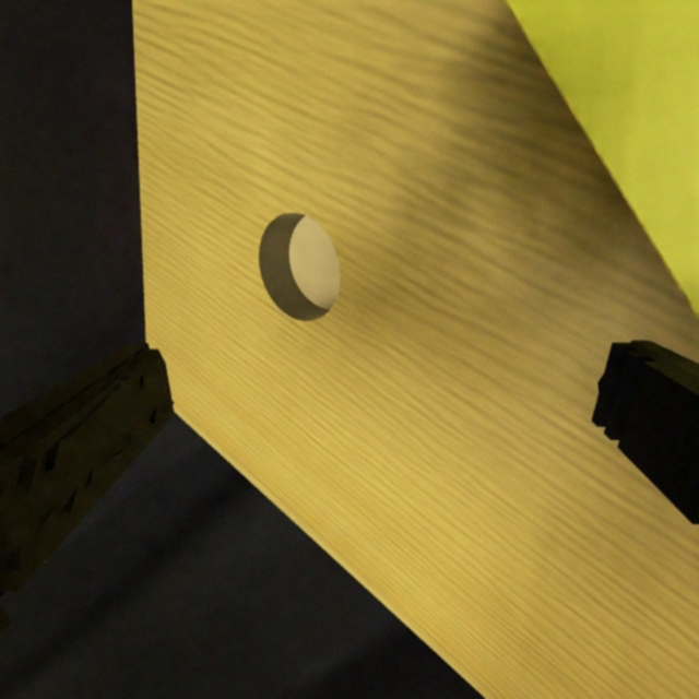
Estimate how far the spot at pixel (156, 427) lies from the spot at pixel (104, 481) in the physical scene.
[A] 28 mm [B] 14 mm
=> B
Estimate how far the spot at pixel (698, 58) lies from the spot at pixel (654, 203) in the physical scene.
[A] 17 mm [B] 36 mm
=> A
Estimate how far the spot at pixel (118, 443) lies from the spot at pixel (623, 366) in the physical scene.
[A] 83 mm [B] 778 mm [C] 368 mm [D] 174 mm
=> A
At what distance from the camera does the spot at pixel (165, 411) appear?
[A] 100 mm [B] 70 mm
=> B
I want to know how far the spot at pixel (104, 481) is from the camera.
[A] 39 mm [B] 55 mm
=> B
Say the depth of the spot at pixel (654, 203).
[A] 53 mm [B] 25 mm
=> A
